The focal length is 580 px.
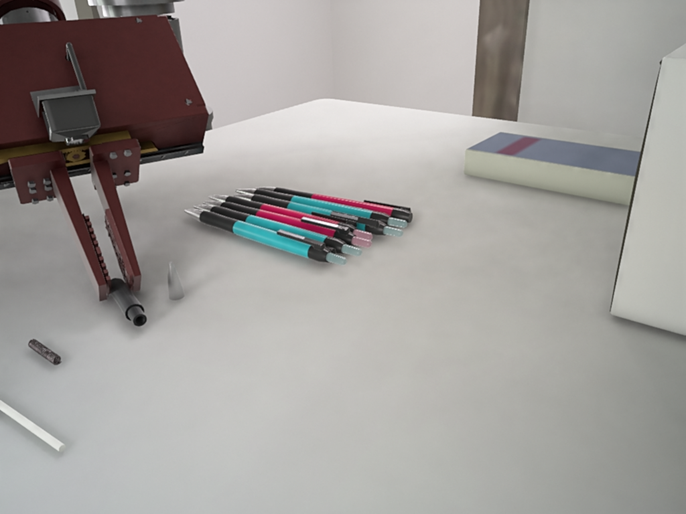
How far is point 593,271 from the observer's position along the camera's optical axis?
1.093ft

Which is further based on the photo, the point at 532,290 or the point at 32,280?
the point at 32,280

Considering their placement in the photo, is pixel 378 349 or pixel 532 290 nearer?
pixel 378 349

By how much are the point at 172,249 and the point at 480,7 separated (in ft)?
1.855

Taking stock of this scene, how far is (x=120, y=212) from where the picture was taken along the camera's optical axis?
32.2 cm

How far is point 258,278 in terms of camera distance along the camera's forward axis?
0.338 meters

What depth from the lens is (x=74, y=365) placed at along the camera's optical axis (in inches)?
10.54

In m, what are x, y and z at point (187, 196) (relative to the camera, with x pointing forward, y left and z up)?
(0.466, 0.125, 0.049)

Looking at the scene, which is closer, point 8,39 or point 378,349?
point 378,349

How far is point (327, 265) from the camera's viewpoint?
1.149ft

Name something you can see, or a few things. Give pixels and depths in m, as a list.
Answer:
- white ink refill (47, 438): 0.221 m
- turquoise pen (283, 237): 0.365 m
- small metal spring (55, 357): 0.266 m
- flat rectangular box (607, 174): 0.418 m

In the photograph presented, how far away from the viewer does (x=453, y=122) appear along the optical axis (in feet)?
2.163

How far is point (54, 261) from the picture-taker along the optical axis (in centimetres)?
36.7

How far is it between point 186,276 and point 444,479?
0.201 m

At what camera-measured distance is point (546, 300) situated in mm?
306

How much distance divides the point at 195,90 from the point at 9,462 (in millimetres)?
236

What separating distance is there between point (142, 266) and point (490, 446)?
9.30 inches

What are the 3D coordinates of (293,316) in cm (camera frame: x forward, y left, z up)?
(29.9, 2.5, -3.1)
